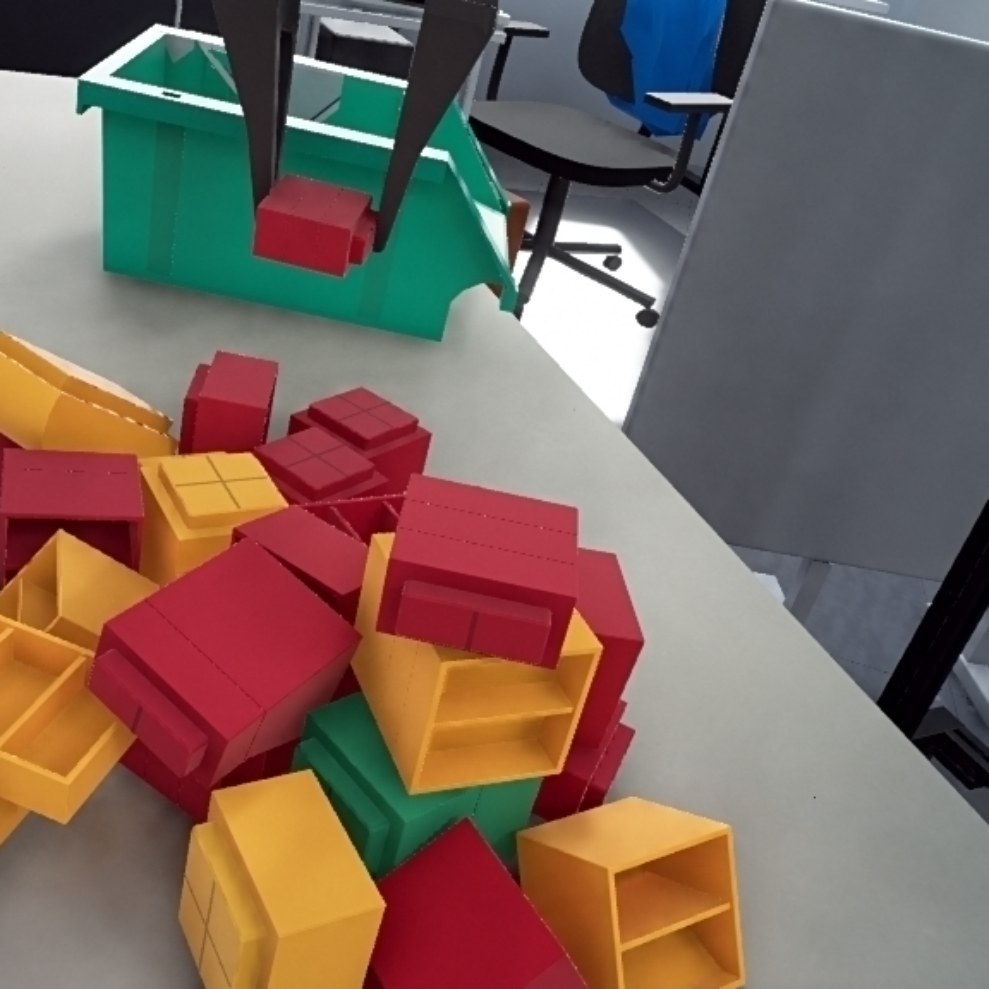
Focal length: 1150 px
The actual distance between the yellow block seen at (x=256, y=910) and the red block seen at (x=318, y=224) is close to 8in.
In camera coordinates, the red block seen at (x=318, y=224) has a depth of 13in.
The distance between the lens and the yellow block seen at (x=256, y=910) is 7in.
